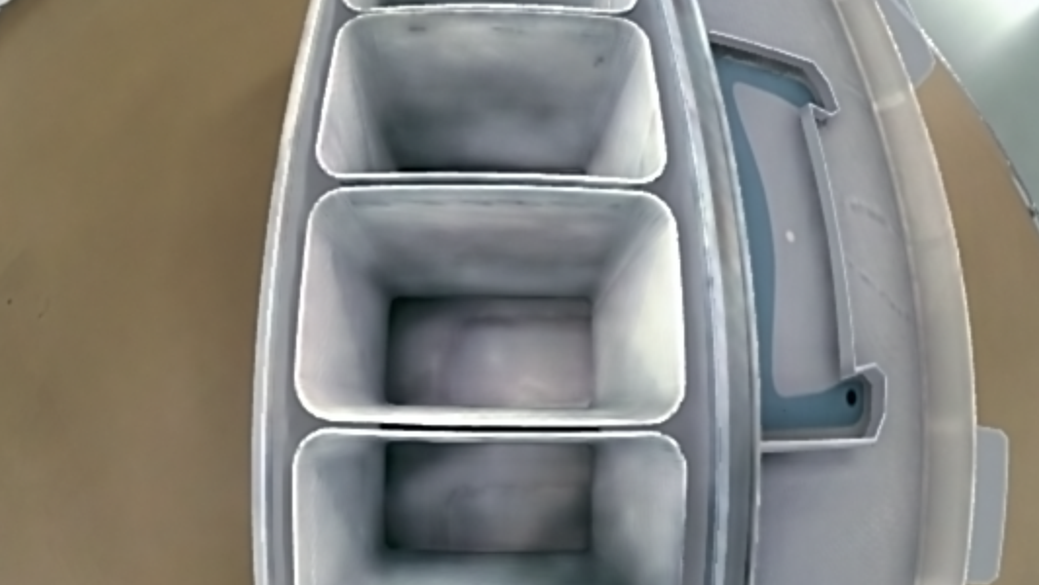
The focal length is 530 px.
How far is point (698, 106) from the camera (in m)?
0.123
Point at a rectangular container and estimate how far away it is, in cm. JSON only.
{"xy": [558, 305], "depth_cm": 21.2}
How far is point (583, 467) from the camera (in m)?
0.201
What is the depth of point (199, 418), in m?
0.212
